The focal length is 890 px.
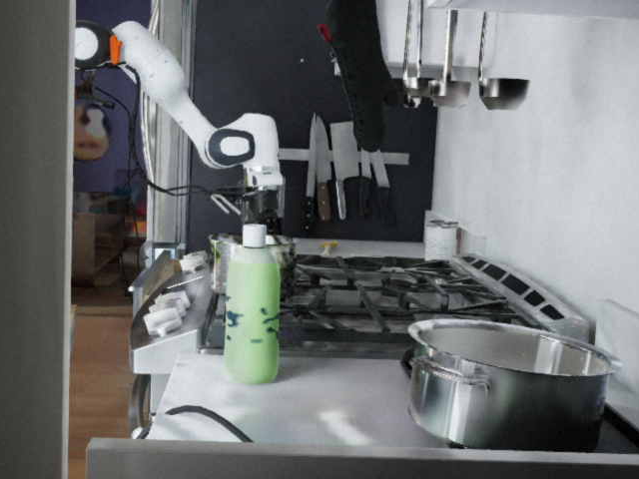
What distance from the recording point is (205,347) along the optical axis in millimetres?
1300

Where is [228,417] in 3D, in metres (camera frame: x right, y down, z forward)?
(-0.105, 0.204, 1.020)

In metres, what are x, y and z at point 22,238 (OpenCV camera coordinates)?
(-0.183, -0.001, 0.550)

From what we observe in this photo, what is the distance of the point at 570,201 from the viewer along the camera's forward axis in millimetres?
1529

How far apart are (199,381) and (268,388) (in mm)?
93

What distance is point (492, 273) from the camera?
70.28 inches

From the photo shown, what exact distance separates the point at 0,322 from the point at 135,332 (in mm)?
886

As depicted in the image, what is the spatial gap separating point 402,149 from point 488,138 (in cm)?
64.3

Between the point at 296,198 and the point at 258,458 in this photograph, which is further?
the point at 296,198

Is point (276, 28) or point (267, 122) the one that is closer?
point (267, 122)

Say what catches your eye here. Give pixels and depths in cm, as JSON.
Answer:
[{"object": "green bottle", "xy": [257, 344], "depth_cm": 114.1}, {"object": "steel pot", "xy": [510, 402], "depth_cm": 85.1}, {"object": "black oven mitt", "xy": [355, 28], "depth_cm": 194.4}, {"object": "knife", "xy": [312, 157], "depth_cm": 270.7}]

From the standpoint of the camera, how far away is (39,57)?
1.762ft

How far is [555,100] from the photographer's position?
1629mm

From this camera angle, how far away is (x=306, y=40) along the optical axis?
2.676 m

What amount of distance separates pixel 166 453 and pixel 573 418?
1.421 feet

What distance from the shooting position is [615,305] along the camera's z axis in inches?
50.72

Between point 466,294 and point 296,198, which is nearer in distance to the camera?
point 466,294

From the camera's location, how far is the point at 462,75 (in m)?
2.417
